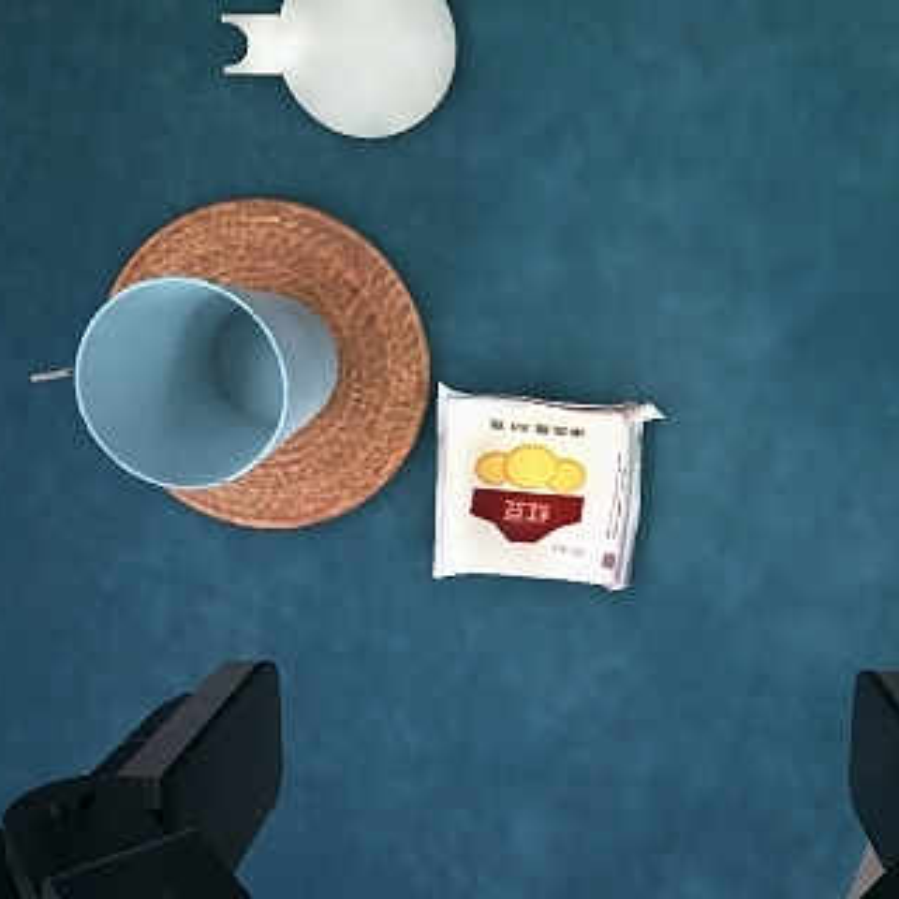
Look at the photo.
(1) How far forward until the jaws are level with pixel (276, 234)?
Solution: 31.4 centimeters
(2) Should the hand be moved left or right to match up with pixel (285, 49)?
Solution: left
(3) How far forward along the approach axis does pixel (532, 571) sit relative to the gripper's fingertips?
Solution: 29.3 centimeters
